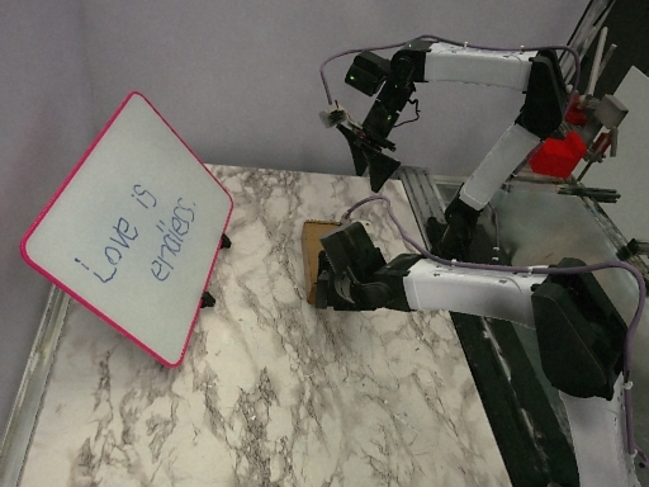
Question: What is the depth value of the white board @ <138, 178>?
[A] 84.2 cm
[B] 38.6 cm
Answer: A

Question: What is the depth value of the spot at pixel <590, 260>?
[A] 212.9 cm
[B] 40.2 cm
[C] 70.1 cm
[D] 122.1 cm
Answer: D

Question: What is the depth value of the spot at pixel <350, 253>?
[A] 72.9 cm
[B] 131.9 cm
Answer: A

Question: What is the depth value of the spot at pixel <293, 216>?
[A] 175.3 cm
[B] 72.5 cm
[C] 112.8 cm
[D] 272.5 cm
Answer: C

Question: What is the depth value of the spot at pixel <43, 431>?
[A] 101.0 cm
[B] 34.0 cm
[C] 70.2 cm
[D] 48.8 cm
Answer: C

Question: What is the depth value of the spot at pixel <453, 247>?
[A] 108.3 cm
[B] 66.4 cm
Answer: A

